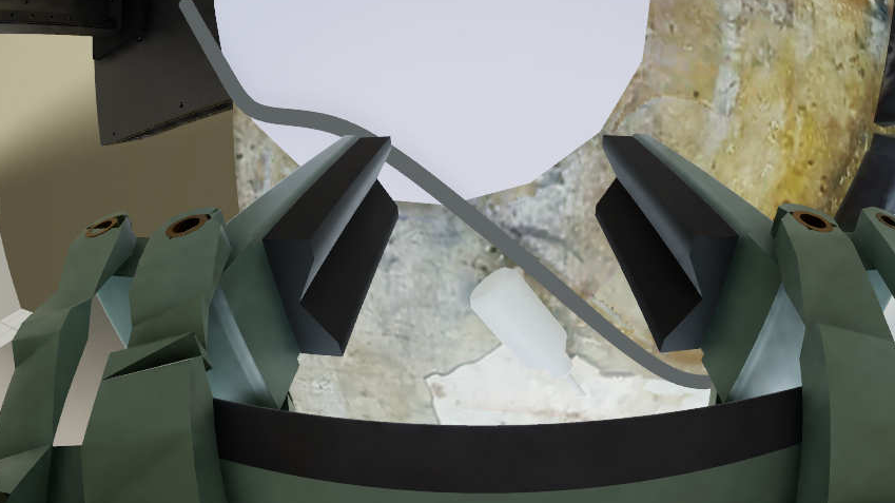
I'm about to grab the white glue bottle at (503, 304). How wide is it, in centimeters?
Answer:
2.6 centimeters
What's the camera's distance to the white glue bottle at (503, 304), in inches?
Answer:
6.9 inches
